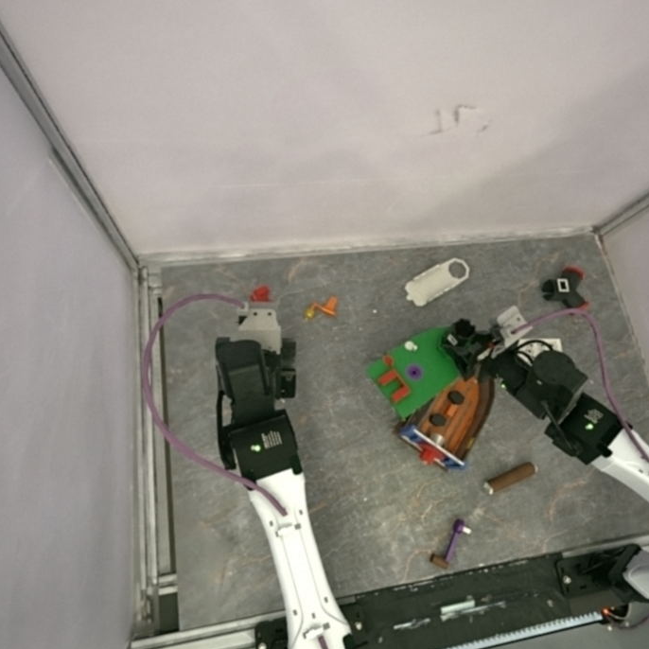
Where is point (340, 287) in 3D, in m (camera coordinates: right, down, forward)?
(0.036, -0.086, 1.053)

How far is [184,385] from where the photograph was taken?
37.14 inches

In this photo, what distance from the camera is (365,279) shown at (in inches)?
42.00

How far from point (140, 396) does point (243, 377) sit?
0.505m

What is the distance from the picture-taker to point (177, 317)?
981 millimetres

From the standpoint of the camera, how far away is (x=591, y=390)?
106.7cm

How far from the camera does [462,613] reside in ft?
2.927

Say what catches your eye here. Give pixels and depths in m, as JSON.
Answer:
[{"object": "off-white elongated plate", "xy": [435, 287], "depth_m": 1.083}, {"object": "dark grey branching pipe", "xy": [573, 279], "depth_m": 1.093}, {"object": "handle", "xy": [496, 482], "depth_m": 0.950}, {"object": "green boat-shaped panel", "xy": [420, 355], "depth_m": 0.864}]

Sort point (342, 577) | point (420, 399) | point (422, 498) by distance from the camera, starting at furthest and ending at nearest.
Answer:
point (422, 498), point (342, 577), point (420, 399)

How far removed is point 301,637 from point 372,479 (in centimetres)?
50.5

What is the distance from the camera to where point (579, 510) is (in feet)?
3.228

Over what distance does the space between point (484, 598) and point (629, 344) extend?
27.01 inches

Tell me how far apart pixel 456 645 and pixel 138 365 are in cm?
83.1

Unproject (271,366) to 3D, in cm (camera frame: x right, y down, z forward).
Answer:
(-7.7, 6.2, 67.4)

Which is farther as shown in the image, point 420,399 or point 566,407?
point 420,399

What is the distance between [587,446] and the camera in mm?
645

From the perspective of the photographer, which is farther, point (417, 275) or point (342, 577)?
point (417, 275)

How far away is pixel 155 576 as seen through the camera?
2.824 feet
